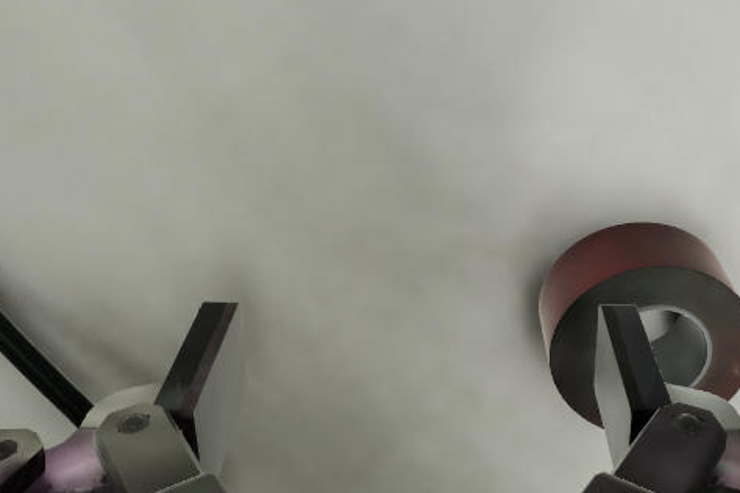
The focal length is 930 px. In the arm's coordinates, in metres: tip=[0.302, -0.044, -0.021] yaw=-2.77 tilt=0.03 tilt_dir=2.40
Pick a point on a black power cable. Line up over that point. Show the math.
Black power cable: pixel (35, 370)
Going straight down, the gripper lands at: (424, 219)
Error right in the picture ~ -0.101 m
Error up in the picture ~ -0.035 m
Picture right, in the arm's axes = (cos(yaw), sin(yaw)) = (cos(-2.77), sin(-2.77)) = (-0.932, -0.363)
Picture up, in the arm's axes = (-sin(yaw), cos(yaw)) = (0.363, -0.932)
Move = error right * picture right + error up * picture up = -0.101 * (-0.932, -0.363) + (-0.035) * (0.363, -0.932) = (0.081, 0.069) m
Goal = tip + move = (0.302, -0.044) + (0.081, 0.069) = (0.383, 0.025) m
Distance to move = sqrt(0.081**2 + 0.069**2) = 0.106 m
Lined up already (within 0.02 m)? 0.106 >= 0.02, so no
